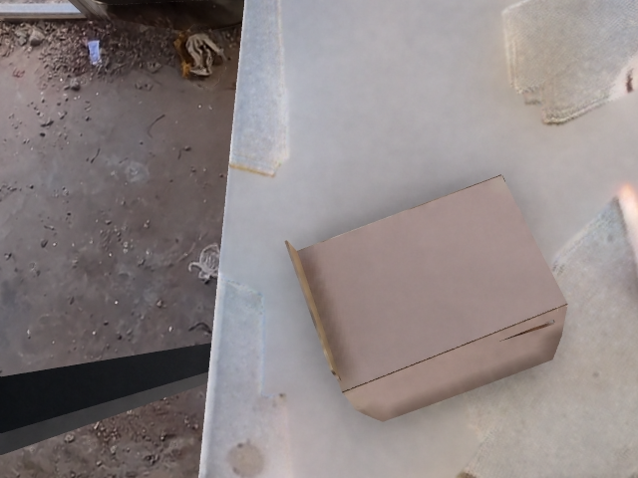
Estimate depth: the small brown cardboard box. (in mm) Number only.
234
open gripper how much for the small brown cardboard box? (in mm) Number only.
93
